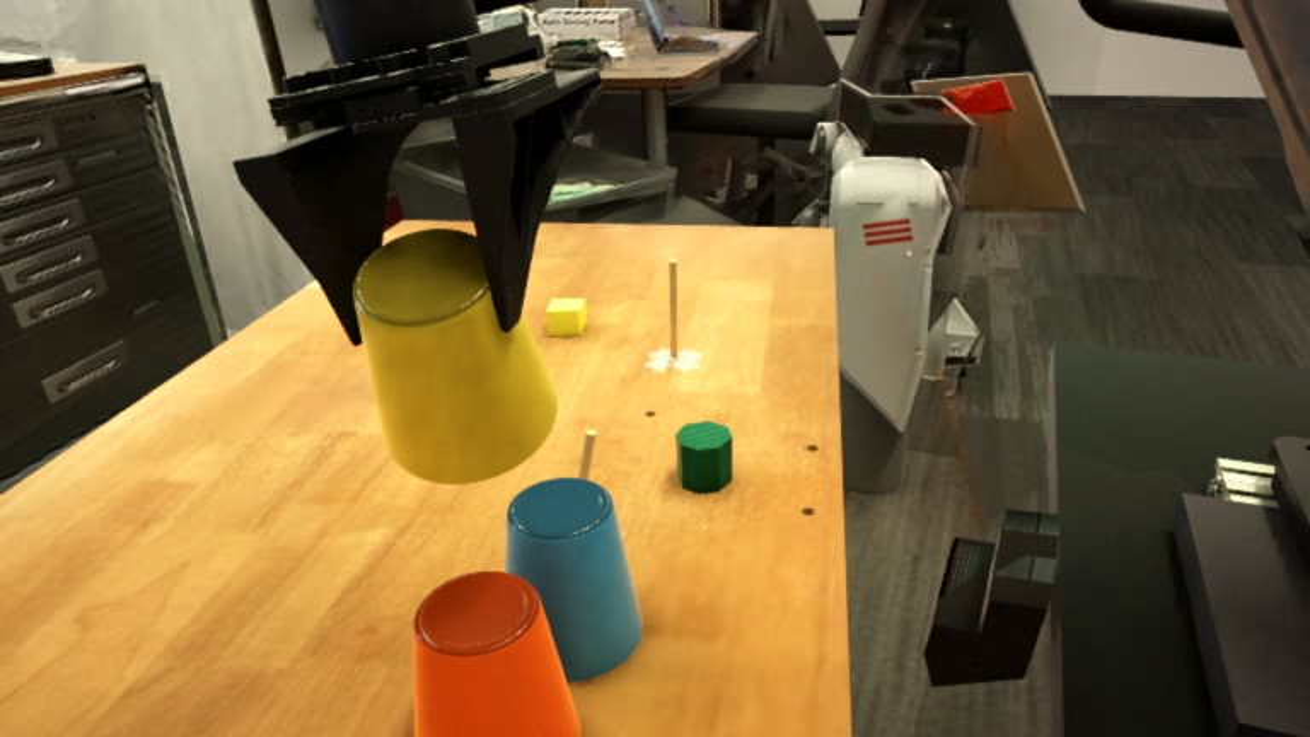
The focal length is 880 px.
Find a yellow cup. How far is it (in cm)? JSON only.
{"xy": [434, 388], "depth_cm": 32.8}
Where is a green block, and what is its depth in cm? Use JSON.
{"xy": [713, 451], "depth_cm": 58.4}
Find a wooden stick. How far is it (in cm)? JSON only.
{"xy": [662, 364], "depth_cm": 77.9}
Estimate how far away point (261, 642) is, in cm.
48.6
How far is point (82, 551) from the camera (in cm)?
56.7
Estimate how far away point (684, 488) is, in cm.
60.3
